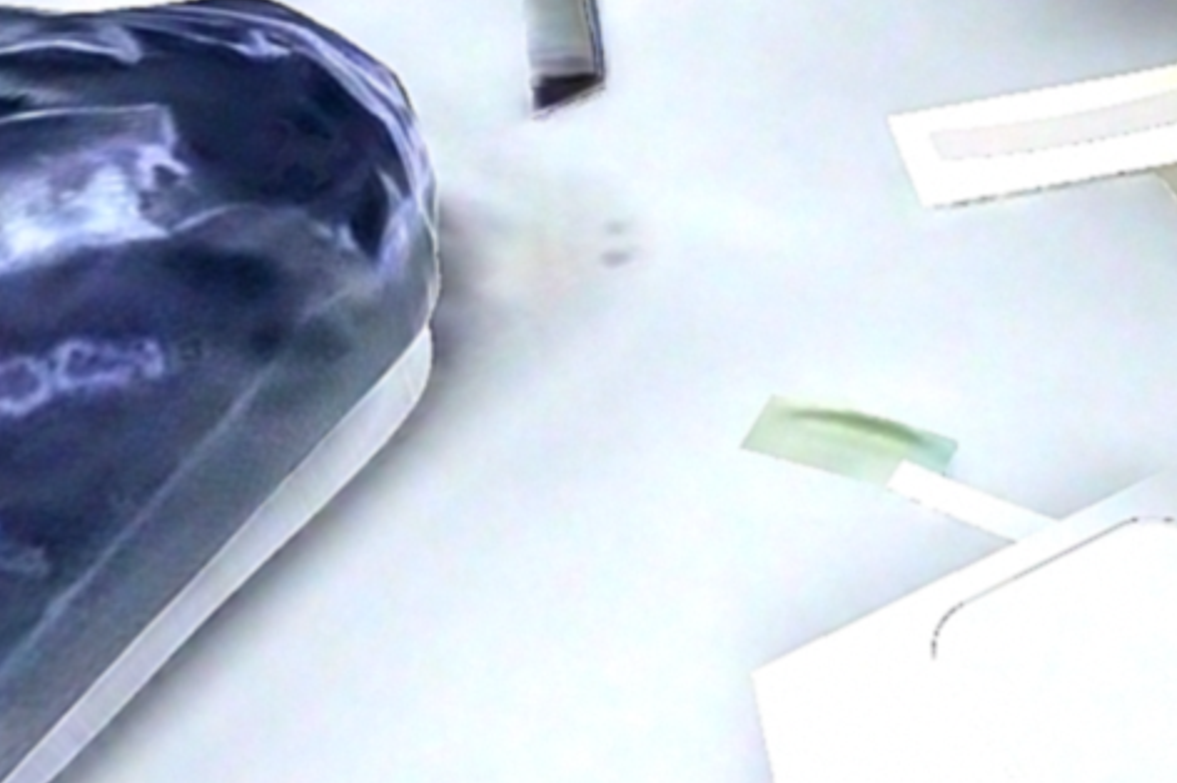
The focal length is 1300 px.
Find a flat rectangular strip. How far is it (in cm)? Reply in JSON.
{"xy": [1063, 133], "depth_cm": 34.0}
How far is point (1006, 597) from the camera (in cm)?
18.3
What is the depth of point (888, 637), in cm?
18.0
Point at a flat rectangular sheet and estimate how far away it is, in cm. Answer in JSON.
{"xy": [943, 178], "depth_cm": 33.2}
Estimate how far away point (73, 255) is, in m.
0.23
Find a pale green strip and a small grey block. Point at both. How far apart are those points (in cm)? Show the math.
Pale green strip: pixel (846, 435), depth ~ 26.7 cm
Small grey block: pixel (564, 81), depth ~ 38.9 cm
Offset in the image plane ~ 12.0 cm
Depth offset = 38.9 - 26.7 = 12.2 cm
Straight-line distance = sqrt(offset in the image plane**2 + depth offset**2) = sqrt(12.0**2 + 12.2**2) = 17.1 cm
